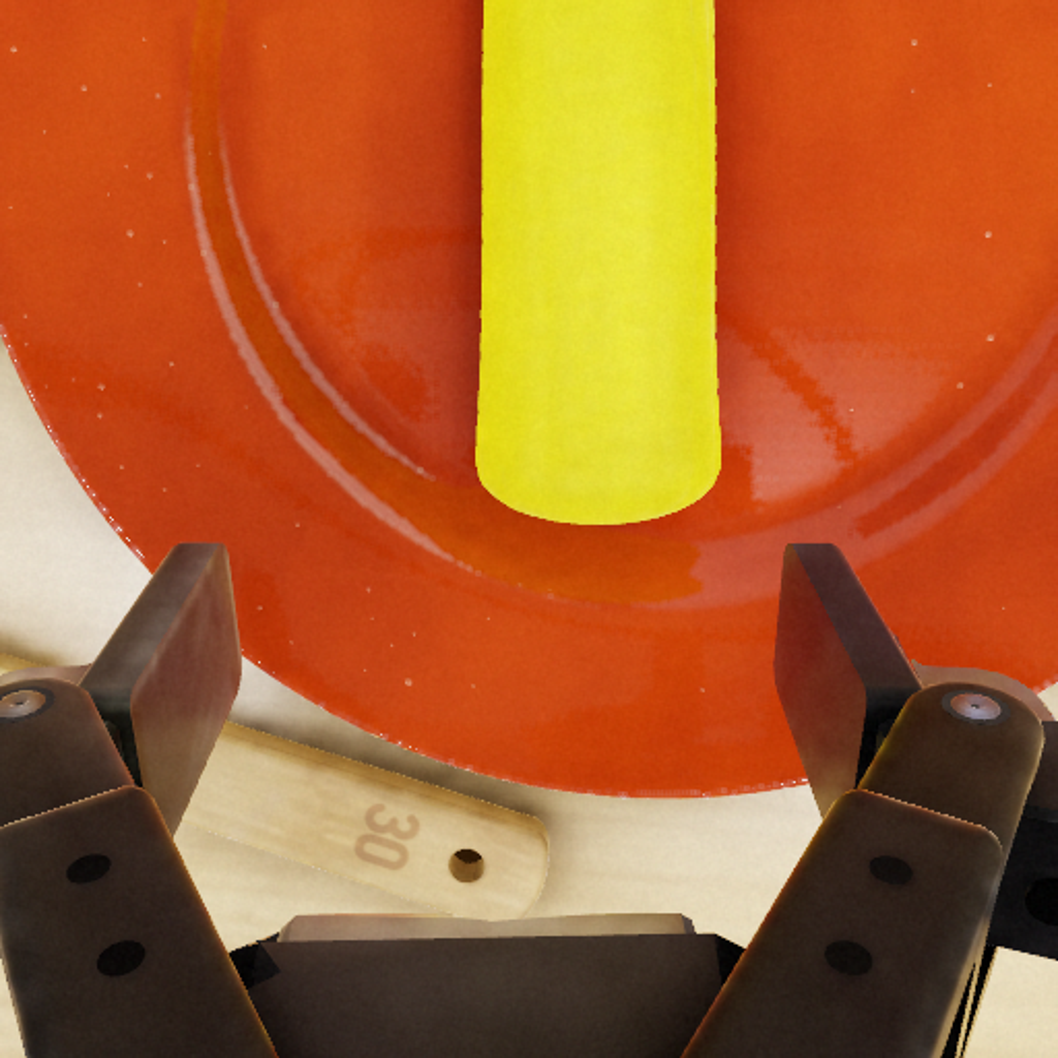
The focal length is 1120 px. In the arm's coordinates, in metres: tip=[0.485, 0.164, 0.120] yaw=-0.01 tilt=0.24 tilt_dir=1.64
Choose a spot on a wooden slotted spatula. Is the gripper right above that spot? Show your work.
Wooden slotted spatula: pixel (372, 802)
Going straight down, the gripper lands at: (521, 506)
Gap right in the image ≈ -0.030 m
Gap up in the image ≈ -0.062 m
Image right, in the arm's axes = (cos(yaw), sin(yaw)) = (cos(-0.01), sin(-0.01)) = (1.000, -0.010)
Image up, in the arm's axes = (-sin(yaw), cos(yaw)) = (0.010, 1.000)
Move = gap right · image right + gap up · image up = -0.030 · (1.000, -0.010) + (-0.062) · (0.010, 1.000) = (-0.031, -0.062) m
Goal = tip + move = (0.485, 0.164) + (-0.031, -0.062) = (0.454, 0.102) m
Length of the move = √((-0.031)² + (-0.062)²) = 0.069 m
Lined up (within 0.02 m)? 0.069 ≥ 0.02, so no
